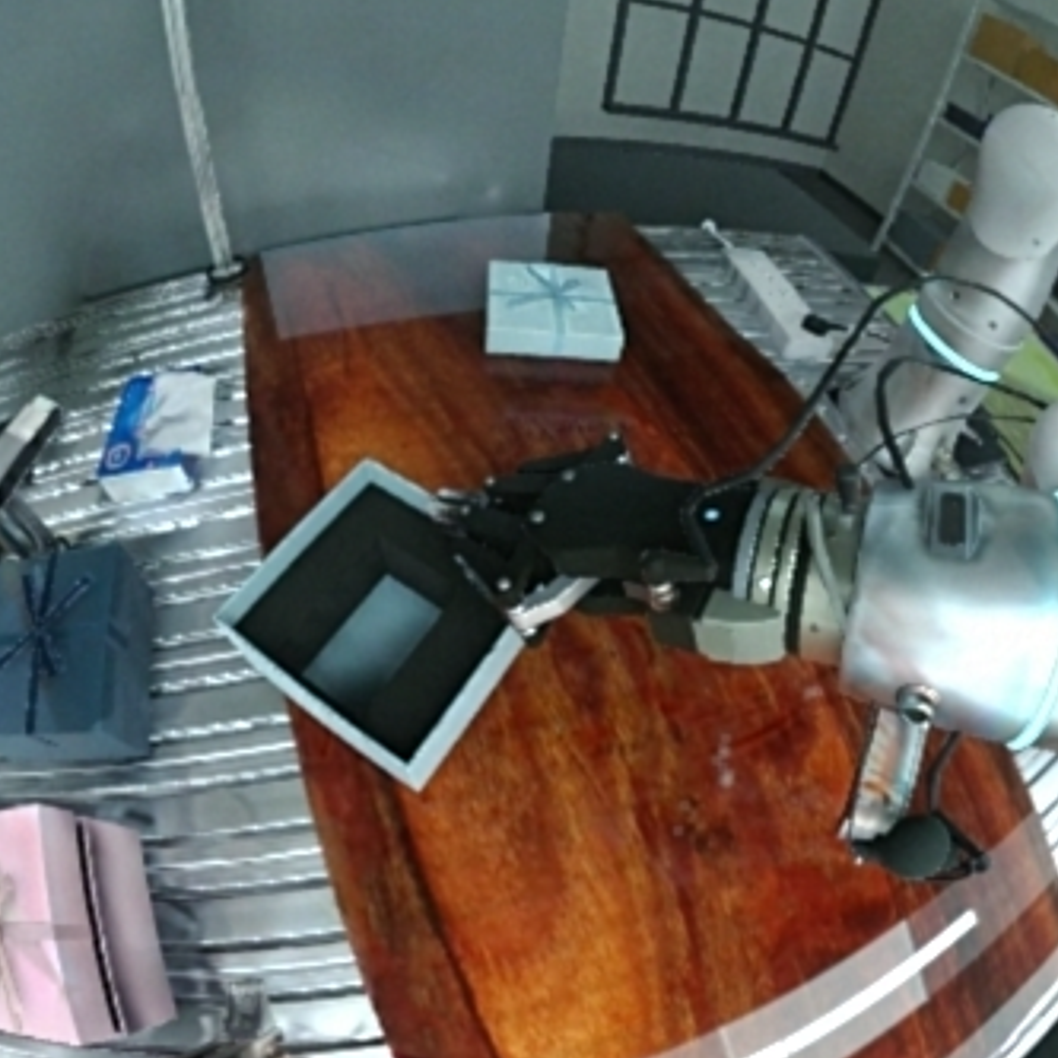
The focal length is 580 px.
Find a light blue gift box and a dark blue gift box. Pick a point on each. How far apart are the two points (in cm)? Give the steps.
Light blue gift box: at (395, 643), depth ≈ 38.1 cm
Dark blue gift box: at (135, 706), depth ≈ 35.9 cm
Gap in the image plane ≈ 20.8 cm
Depth gap = 38.1 - 35.9 = 2.2 cm
Distance = √(gap in the image plane² + depth gap²) = √(20.8² + 2.2²) = 20.9 cm
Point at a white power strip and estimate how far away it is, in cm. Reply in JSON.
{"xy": [783, 309], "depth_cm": 68.7}
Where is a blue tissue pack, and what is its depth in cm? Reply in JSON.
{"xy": [182, 401], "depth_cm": 48.8}
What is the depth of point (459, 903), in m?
0.332
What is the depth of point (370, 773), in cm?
37.7
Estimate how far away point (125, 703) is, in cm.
34.5
